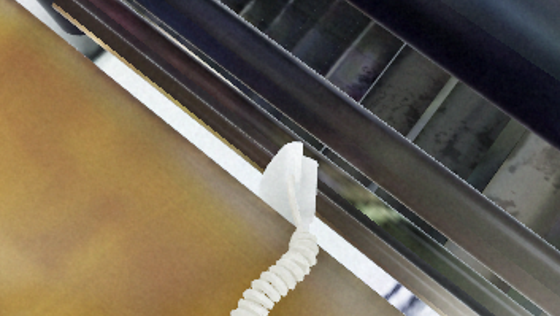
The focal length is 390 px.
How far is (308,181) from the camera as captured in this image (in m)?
0.224

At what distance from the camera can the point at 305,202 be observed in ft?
0.722

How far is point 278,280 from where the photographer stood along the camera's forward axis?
0.159 m

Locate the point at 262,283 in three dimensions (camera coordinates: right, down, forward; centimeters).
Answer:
(-0.7, 5.2, 15.7)

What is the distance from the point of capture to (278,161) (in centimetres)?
23.1

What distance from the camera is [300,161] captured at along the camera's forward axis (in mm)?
222

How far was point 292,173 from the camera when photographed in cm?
22.0

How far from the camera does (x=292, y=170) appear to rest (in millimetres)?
220

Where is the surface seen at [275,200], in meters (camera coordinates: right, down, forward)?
(-0.003, 0.025, 0.223)

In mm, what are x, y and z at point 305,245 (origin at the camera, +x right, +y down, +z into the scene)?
(11, 40, 174)

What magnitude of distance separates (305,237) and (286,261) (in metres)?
0.018

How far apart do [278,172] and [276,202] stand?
18mm

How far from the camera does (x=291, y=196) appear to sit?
19.8 centimetres

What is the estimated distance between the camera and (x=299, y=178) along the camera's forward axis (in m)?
0.219
